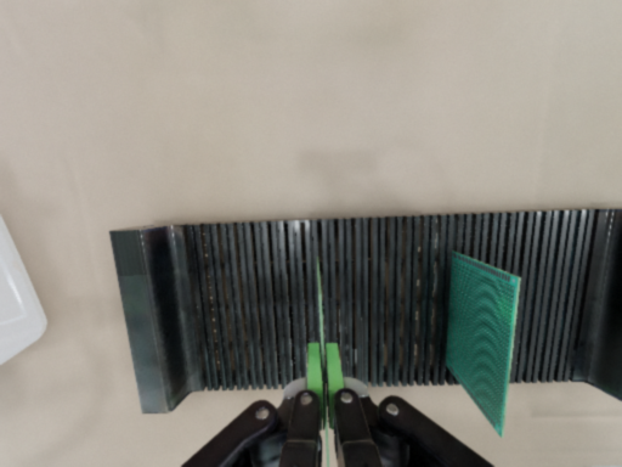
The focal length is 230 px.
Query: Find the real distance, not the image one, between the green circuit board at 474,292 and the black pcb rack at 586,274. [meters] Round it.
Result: Looks like 0.13 m.
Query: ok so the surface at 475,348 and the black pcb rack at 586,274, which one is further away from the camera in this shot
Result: The black pcb rack at 586,274 is the farther one.
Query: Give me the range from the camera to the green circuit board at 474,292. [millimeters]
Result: 188 mm or so.
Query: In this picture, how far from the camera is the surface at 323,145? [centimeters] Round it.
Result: It's about 23 cm away.
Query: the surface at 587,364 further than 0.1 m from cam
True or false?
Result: True.
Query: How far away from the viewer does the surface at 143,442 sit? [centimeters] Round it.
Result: 29 cm or so.
